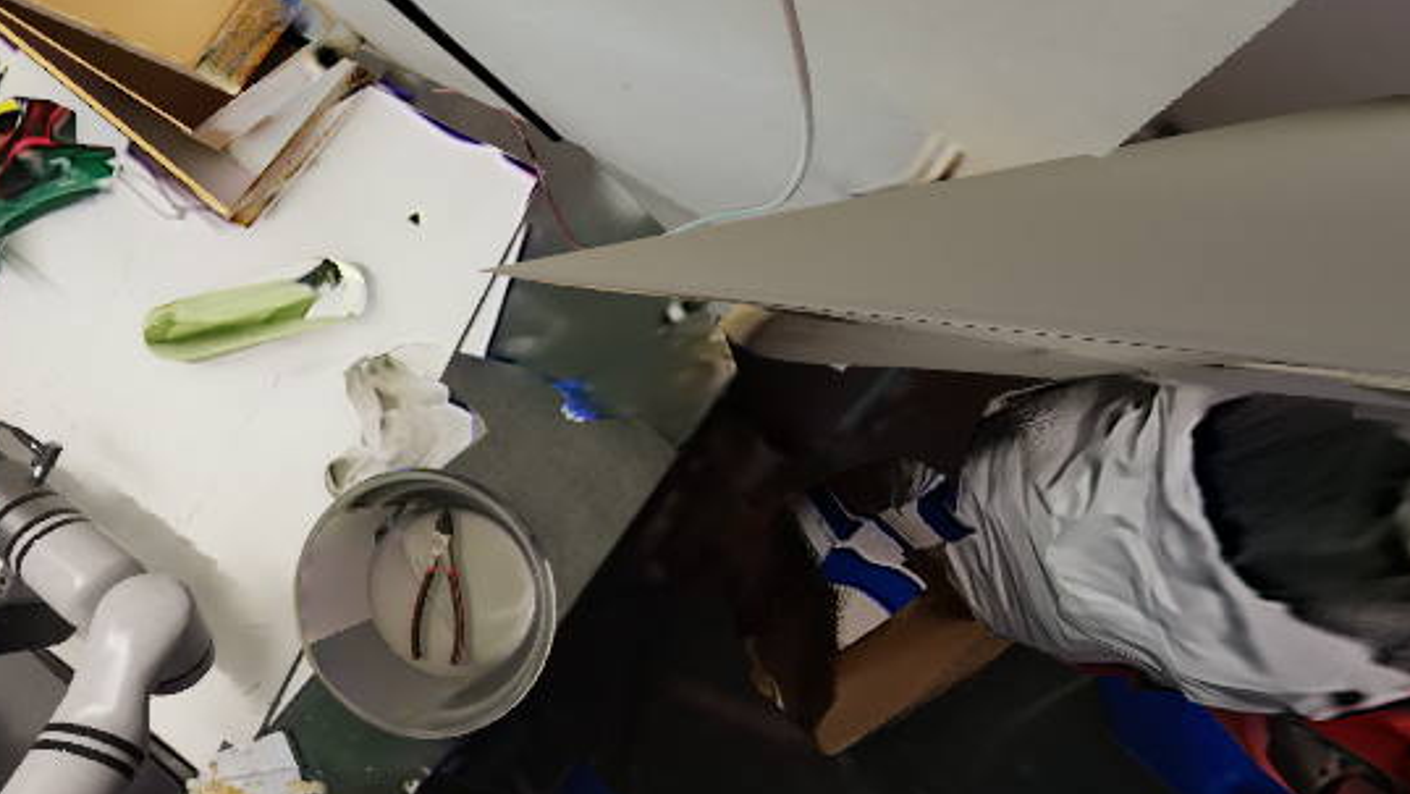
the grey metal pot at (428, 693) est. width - 19.7 cm
